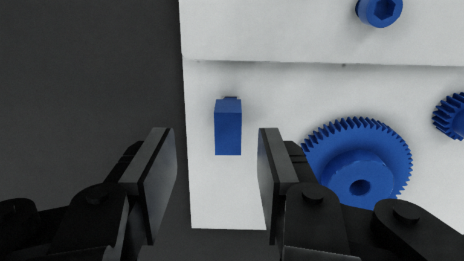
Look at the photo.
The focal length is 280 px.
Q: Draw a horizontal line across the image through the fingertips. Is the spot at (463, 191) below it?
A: yes
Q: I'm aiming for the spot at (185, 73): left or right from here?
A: left
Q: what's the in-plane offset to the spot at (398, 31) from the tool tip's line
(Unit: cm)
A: 7.5 cm right and 4.1 cm up
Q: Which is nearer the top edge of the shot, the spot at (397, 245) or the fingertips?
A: the fingertips
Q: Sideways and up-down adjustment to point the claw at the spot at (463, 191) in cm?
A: 14.5 cm right and 5.1 cm down
